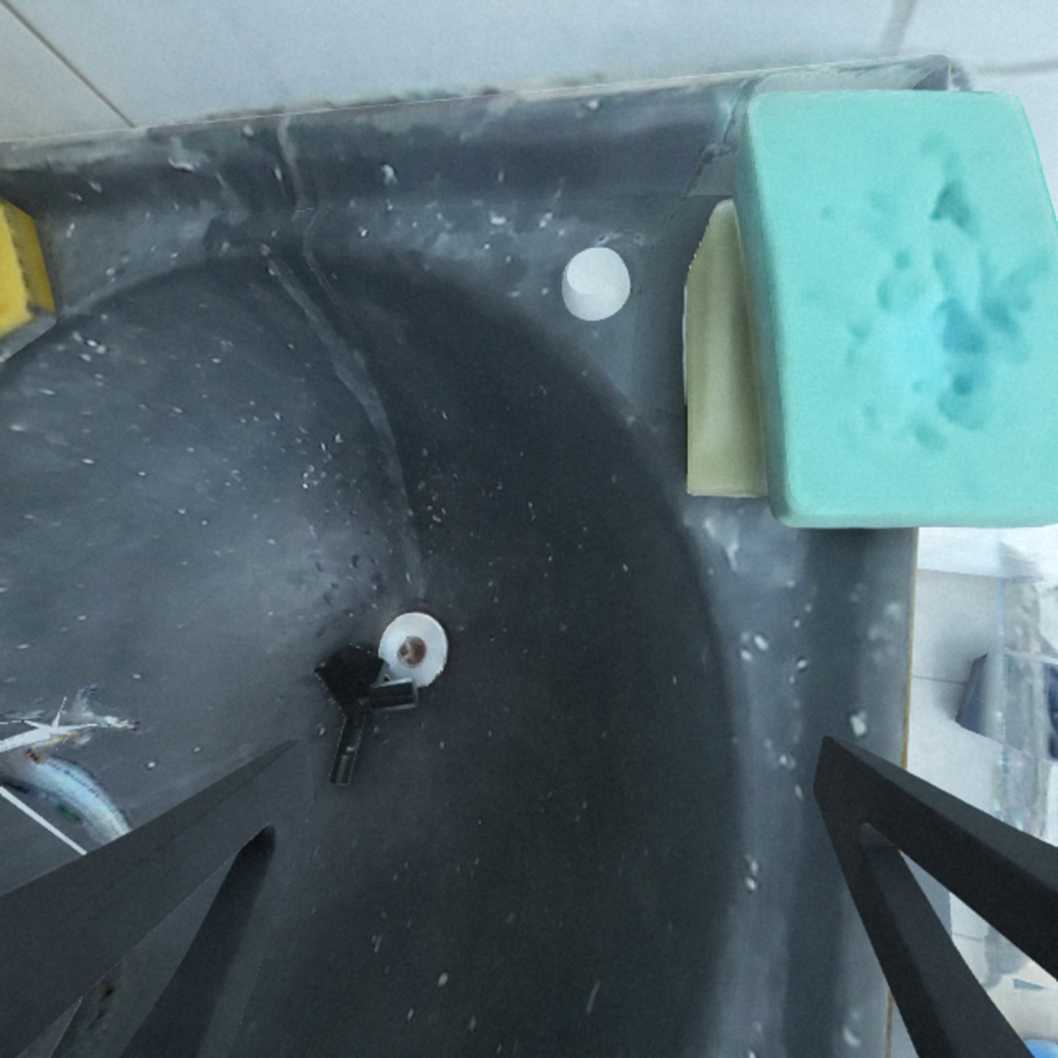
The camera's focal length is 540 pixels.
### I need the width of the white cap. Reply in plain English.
Somewhere near 2.5 centimeters.

